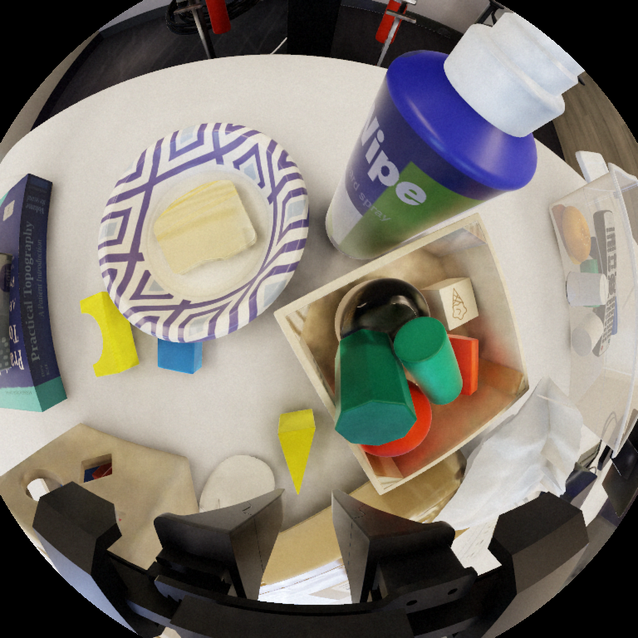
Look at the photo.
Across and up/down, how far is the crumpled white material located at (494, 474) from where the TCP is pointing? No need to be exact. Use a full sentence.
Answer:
Relative to where the gripper currently aims, the crumpled white material lies 0.13 meters right and 0.01 meters down.
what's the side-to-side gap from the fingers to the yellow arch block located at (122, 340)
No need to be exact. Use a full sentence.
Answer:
To be in line with the yellow arch block located at (122, 340), the fingertips should slide 0.14 meters left.
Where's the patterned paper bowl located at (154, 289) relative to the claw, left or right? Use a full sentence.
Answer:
To reach the patterned paper bowl located at (154, 289), the hand has to go left.
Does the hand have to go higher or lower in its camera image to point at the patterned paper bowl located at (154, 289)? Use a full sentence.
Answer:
In the camera picture, the jaws need to travel toward the patterned paper bowl located at (154, 289) by going up.
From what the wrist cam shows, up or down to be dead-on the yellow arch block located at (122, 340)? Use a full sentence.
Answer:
The gripper, to aim squarely at the yellow arch block located at (122, 340), must move in the image up.
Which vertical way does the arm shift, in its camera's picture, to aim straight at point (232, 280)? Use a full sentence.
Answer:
To aim directly at point (232, 280), the end effector must shift, in its own camera frame, up.
